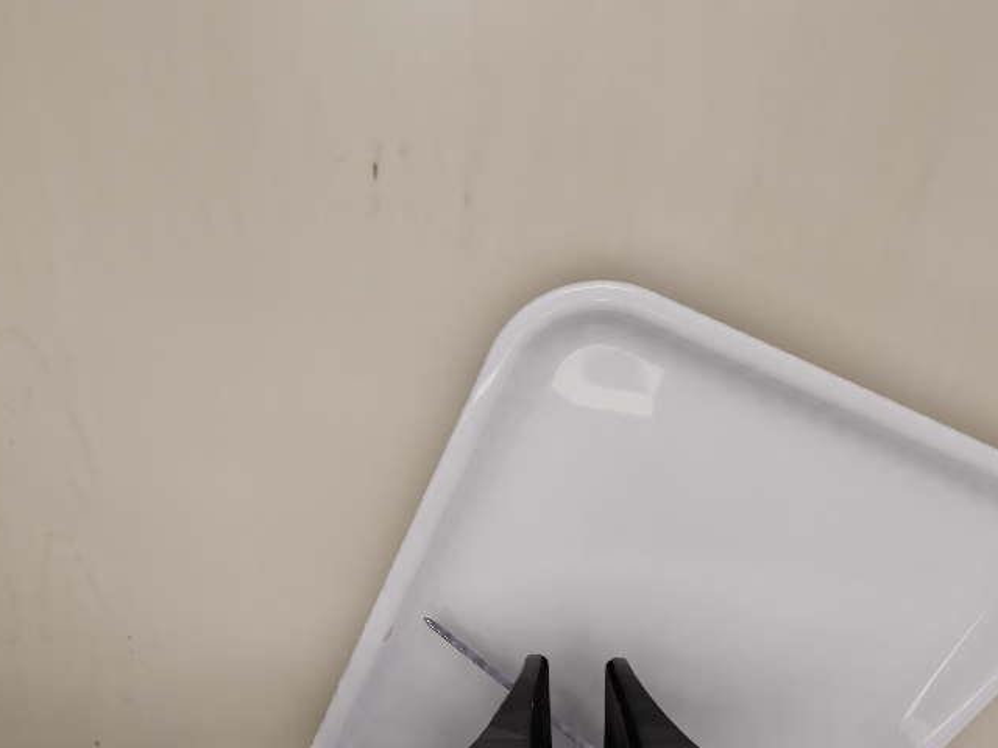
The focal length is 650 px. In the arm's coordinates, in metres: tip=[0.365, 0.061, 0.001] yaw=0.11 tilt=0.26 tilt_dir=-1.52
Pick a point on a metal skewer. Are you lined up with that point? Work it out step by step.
Metal skewer: at (488, 670)
Going straight down, the gripper lands at: (574, 580)
Offset right in the picture ≈ -0.027 m
Offset up in the picture ≈ -0.026 m
Picture right, in the arm's axes = (cos(yaw), sin(yaw)) = (cos(0.11), sin(0.11)) = (0.994, 0.110)
Picture up, in the arm's axes = (-sin(yaw), cos(yaw)) = (-0.110, 0.994)
Move = offset right * picture right + offset up * picture up = -0.027 * (0.994, 0.110) + (-0.026) * (-0.110, 0.994) = (-0.024, -0.029) m
Target = tip + move = (0.365, 0.061) + (-0.024, -0.029) = (0.341, 0.032) m
Distance to move = sqrt((-0.024)^2 + (-0.029)^2) = 0.038 m
Lined up (within 0.02 m)? 0.038 >= 0.02, so no
